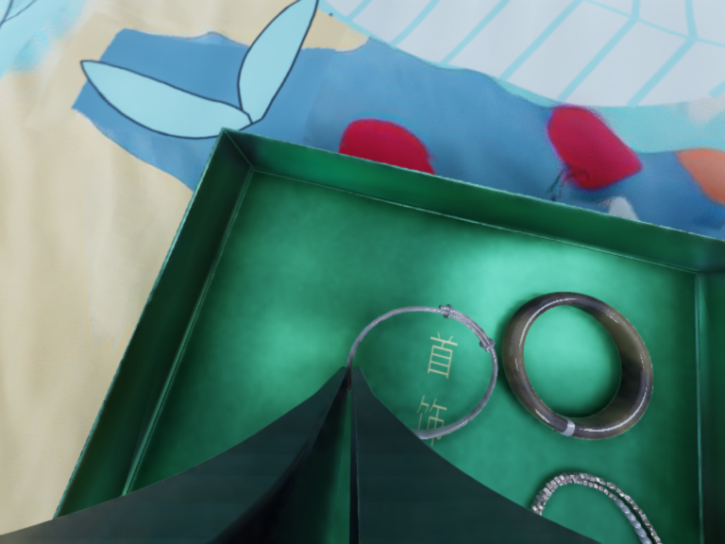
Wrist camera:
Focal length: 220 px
The thin silver bangle located at 470,324 is how far from the silver beaded jewellery located at 585,477? Use millimeters. Leave out the unit. 108
Which would the camera see as farther away: the spot at pixel 367,228 or the thin silver bangle located at 470,324? spot at pixel 367,228
What's the straight distance from the spot at pixel 249,281 over to the dark brown bangle located at 581,428? Use millimeters. Leave out the unit. 195
What is the distance between the spot at pixel 549,361 and the spot at pixel 551,445, measured point to point? Use millimeters. Leave out the unit. 43
Judging from the image, how far is the spot at pixel 704,492 from the spot at pixel 551,331? Use millimeters. Leave out the unit. 105
Estimate the distance between the camera and the spot at pixel 249,281. Use millimeters. Leave out the unit. 136
What's the camera's distance to the silver beaded jewellery located at 585,477? Use millimeters. Leave out the unit. 114
what is distance of the spot at pixel 653,279 to the camera
Use millimeters. Leave out the unit. 136
